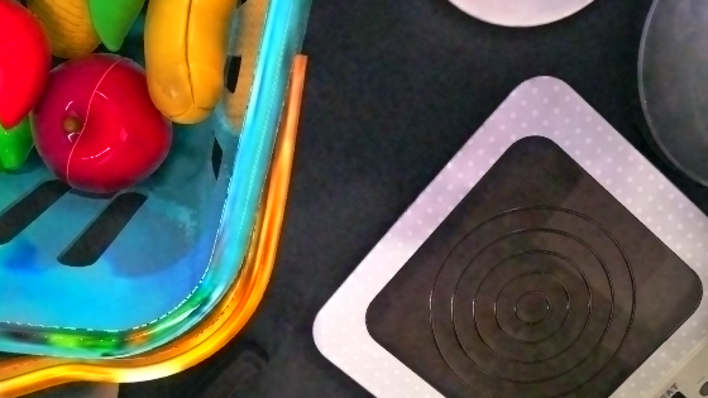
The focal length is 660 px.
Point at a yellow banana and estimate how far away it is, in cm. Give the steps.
Location: (187, 42)
Opposite edges: (144, 25), (228, 39)
Apparent span = √((228 − 144)² + (39 − 25)²) = 85 px
Real span ≈ 3.3 cm
Depth = focal length × real span ÷ apparent span = 660 × 3.3 ÷ 85 = 25.6 cm
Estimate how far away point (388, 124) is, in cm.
30.1
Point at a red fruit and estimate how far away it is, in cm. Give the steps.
Location: (68, 81)
Opposite edges: (43, 161), (92, 53)
Apparent span = √((92 − 43)² + (161 − 53)²) = 119 px
Real span ≈ 4.7 cm
Depth = focal length × real span ÷ apparent span = 660 × 4.7 ÷ 119 = 26.1 cm
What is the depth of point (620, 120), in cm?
30.3
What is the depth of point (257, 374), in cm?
32.9
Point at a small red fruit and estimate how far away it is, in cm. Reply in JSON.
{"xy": [5, 29], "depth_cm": 22.3}
